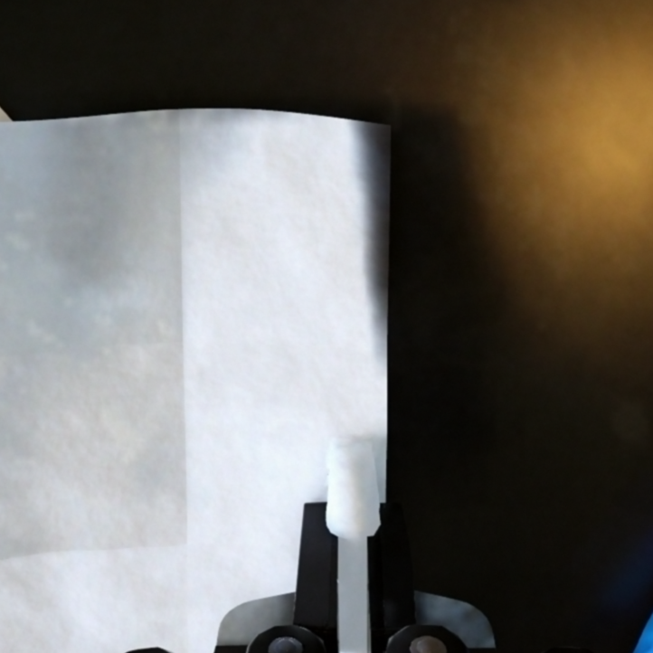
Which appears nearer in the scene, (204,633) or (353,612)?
(353,612)

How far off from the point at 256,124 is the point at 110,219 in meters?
0.032

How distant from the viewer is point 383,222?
0.508ft

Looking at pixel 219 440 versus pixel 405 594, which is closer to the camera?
pixel 405 594

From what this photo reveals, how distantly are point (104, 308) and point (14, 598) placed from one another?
2.41 inches

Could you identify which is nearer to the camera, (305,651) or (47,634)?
(305,651)

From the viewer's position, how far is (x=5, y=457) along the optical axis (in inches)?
6.00

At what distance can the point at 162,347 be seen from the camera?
160 millimetres

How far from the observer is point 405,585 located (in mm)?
135

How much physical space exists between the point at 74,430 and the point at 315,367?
47 millimetres

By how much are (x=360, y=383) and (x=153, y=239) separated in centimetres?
4.8

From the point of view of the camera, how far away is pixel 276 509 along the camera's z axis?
6.42 inches

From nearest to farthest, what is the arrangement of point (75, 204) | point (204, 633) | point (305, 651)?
point (305, 651)
point (75, 204)
point (204, 633)

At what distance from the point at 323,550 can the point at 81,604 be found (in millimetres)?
56

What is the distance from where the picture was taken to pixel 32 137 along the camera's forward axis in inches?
5.59

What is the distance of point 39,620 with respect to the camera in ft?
0.545

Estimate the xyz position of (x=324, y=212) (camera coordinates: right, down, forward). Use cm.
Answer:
(0.0, -2.2, 15.6)

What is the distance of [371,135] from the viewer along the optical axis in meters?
0.154

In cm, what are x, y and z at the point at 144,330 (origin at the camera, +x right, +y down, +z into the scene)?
(-3.5, 0.1, 15.9)

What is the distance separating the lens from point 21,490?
0.155 m

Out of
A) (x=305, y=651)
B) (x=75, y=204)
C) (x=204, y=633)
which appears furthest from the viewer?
(x=204, y=633)

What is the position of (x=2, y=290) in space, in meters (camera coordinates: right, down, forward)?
(-0.057, -0.006, 0.145)
